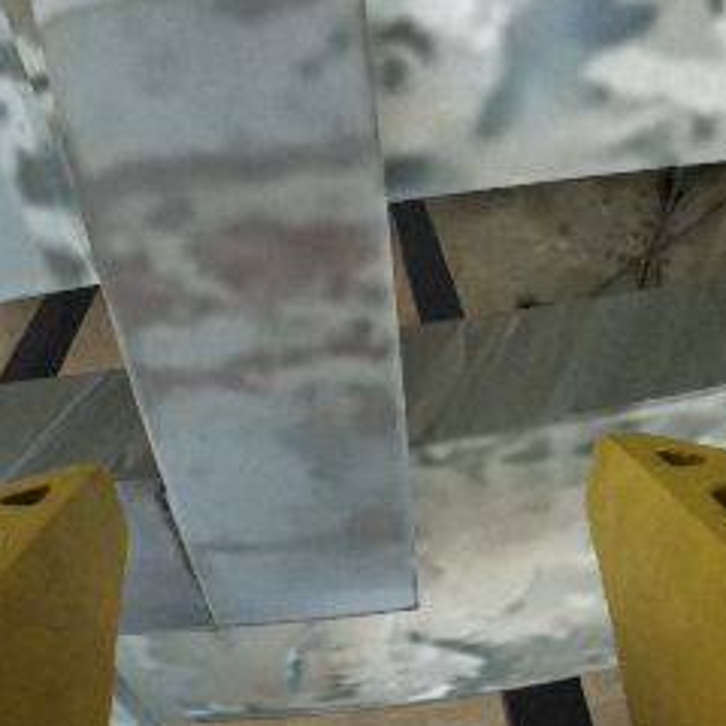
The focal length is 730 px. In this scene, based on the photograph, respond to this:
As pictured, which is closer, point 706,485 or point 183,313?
point 706,485

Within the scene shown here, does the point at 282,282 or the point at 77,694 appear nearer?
the point at 77,694

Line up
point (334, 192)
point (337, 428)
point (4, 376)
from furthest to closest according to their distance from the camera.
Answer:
1. point (4, 376)
2. point (337, 428)
3. point (334, 192)

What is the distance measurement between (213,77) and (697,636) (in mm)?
83

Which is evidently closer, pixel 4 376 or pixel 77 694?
pixel 77 694

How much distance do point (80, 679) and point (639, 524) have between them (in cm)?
6.9

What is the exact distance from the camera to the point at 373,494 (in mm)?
124

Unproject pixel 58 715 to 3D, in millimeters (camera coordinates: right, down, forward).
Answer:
(-33, 40, 71)

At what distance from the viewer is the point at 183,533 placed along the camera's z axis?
0.127 meters

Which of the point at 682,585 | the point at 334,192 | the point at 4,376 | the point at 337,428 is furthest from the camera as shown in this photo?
the point at 4,376

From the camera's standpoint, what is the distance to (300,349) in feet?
0.347

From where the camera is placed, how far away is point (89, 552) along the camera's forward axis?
0.277ft

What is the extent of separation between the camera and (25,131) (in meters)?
0.084

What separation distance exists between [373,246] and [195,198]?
0.025m

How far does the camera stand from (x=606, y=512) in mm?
92

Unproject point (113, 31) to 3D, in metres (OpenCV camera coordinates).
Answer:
(-0.030, -0.040, 0.078)

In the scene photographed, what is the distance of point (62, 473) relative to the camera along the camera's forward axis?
8.7 cm

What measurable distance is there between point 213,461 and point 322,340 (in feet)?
0.097

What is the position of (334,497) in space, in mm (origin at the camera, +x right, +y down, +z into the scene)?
(-5, 23, 124)

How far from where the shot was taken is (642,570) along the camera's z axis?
0.080 meters

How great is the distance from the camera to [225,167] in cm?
8.9

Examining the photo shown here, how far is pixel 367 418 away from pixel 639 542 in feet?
0.157

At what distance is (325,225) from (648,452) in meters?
0.050
